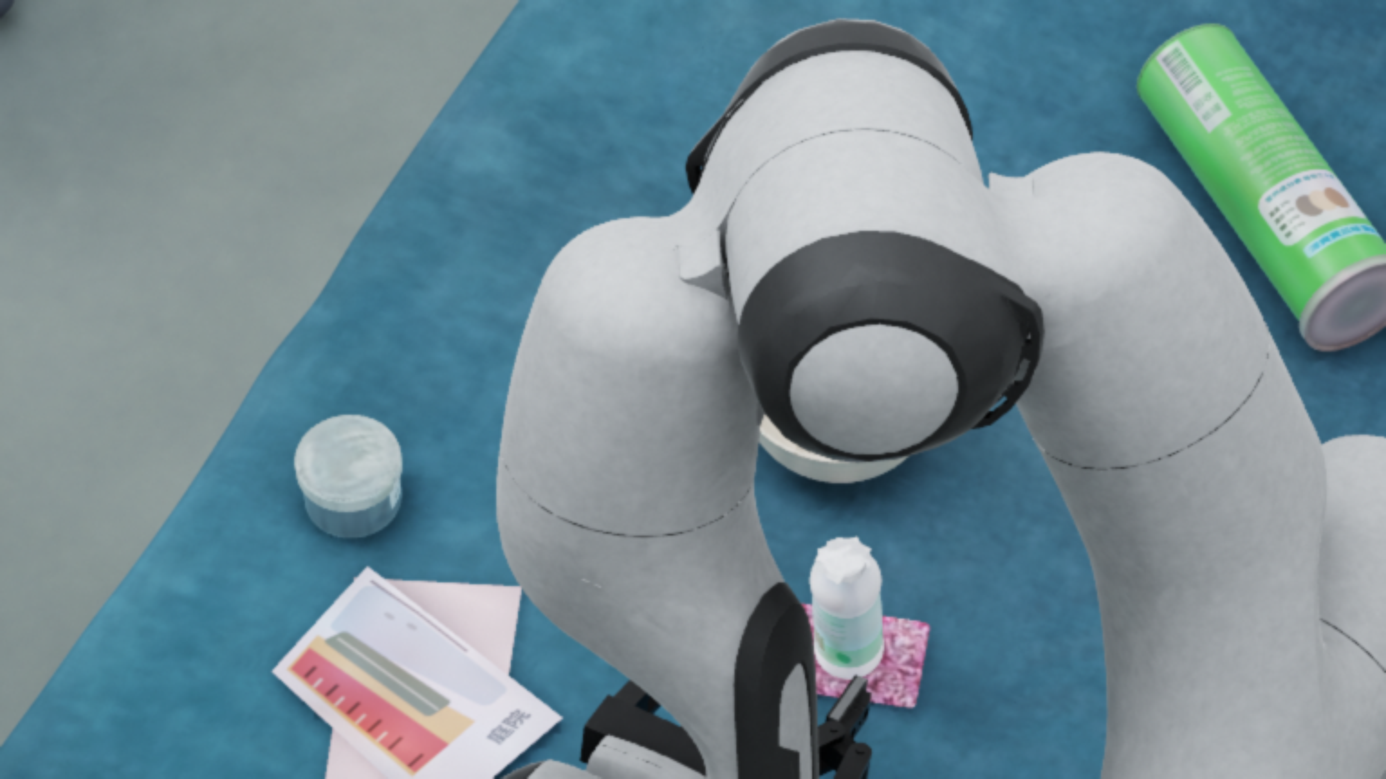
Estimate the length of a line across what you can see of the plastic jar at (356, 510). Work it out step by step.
Physical span ≈ 5.0 cm
Edge pixels: (310, 518), (400, 504)
Span in the image = sqrt((400 - 310)^2 + (518 - 504)^2) = 91 px
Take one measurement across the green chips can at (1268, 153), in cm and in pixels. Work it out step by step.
Physical span ≈ 6.4 cm
Edge pixels: (1211, 195), (1302, 130)
Span in the image = sqrt((1302 - 1211)^2 + (195 - 130)^2) = 112 px
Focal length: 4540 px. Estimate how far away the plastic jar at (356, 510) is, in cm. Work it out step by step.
Depth = focal length * physical span / span in the image = 4540 * 5.0 / 91 = 249.5 cm
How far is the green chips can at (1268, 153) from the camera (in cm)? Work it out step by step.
Depth = focal length * physical span / span in the image = 4540 * 6.4 / 112 = 259.4 cm
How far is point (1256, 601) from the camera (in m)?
1.942
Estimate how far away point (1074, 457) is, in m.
1.909
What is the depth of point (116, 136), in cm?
360.4
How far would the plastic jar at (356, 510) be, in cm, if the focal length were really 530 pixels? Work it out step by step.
Depth = focal length * physical span / span in the image = 530 * 5.0 / 91 = 29.1 cm
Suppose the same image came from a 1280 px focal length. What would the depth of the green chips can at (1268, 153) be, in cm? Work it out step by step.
Depth = focal length * physical span / span in the image = 1280 * 6.4 / 112 = 73.1 cm
